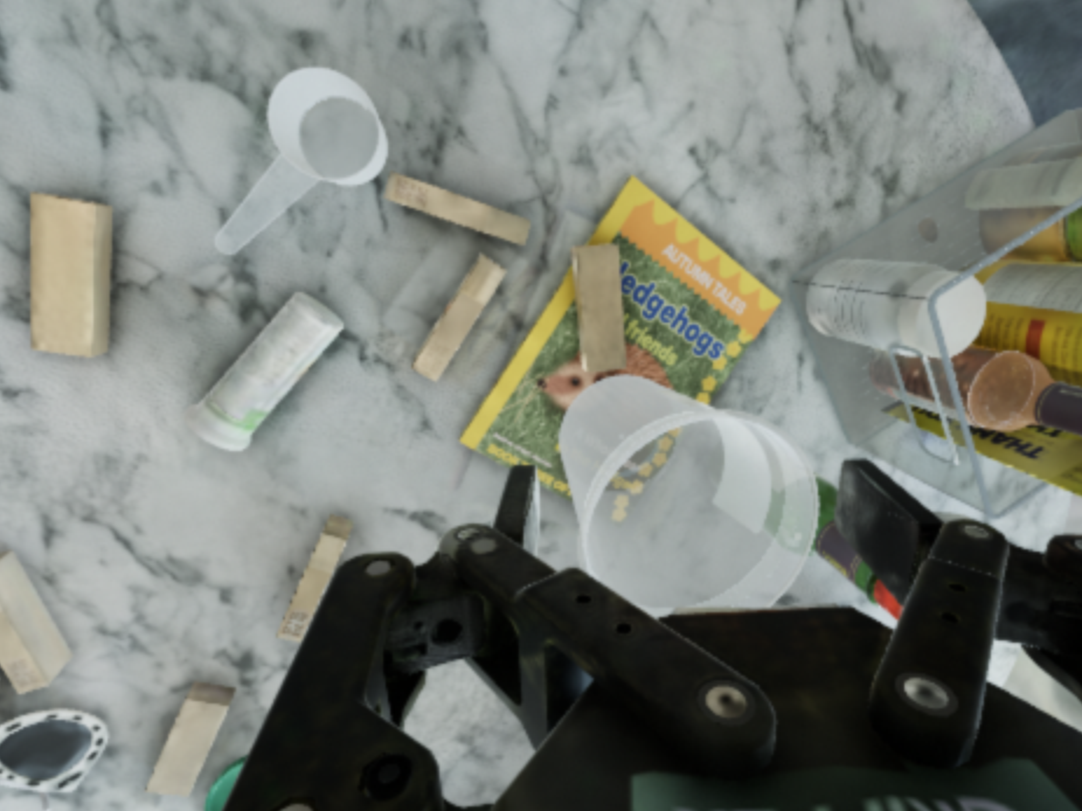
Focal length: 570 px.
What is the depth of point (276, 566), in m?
0.358
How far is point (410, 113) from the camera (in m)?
0.306
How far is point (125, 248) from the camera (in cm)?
29.1
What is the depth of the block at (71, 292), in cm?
27.6
